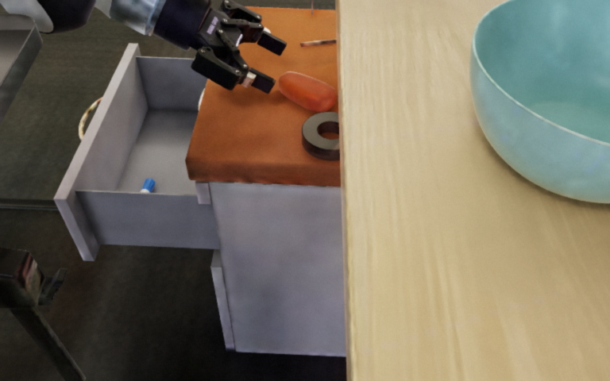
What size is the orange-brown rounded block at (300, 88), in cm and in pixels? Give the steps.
Physical size ≈ 8.7 cm
Edges: (278, 79), (334, 103)
Size in the image = √((334 − 278)² + (103 − 79)²) = 61 px
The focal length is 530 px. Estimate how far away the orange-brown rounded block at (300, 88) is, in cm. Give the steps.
Depth = focal length × physical size / size in the image = 530 × 8.7 / 61 = 75.6 cm
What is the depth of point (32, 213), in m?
1.320
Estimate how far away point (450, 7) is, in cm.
49.4
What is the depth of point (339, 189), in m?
0.692
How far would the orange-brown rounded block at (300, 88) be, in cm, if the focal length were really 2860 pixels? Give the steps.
Depth = focal length × physical size / size in the image = 2860 × 8.7 / 61 = 407.9 cm
